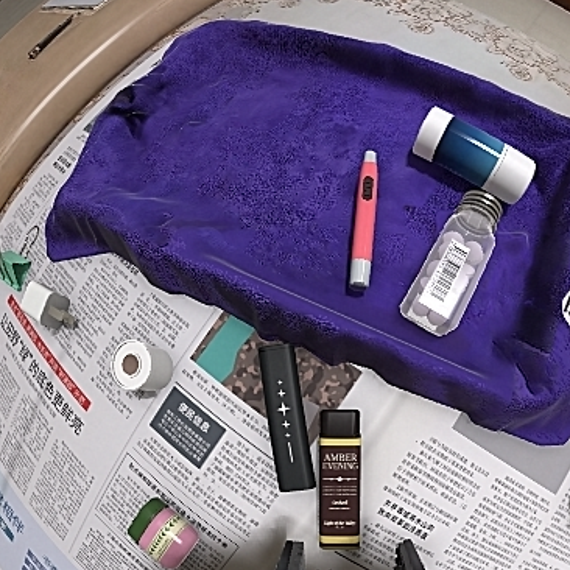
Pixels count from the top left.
distance camera to the clear candy bottle @ 457,268 (mm) ... 160
distance from camera to the spot at pixel 566,335 (mm) ... 139
the white cylinder @ 142,358 depth (from camera) (mm) ... 180
camera depth of the spot at pixel 522,108 (mm) ... 190
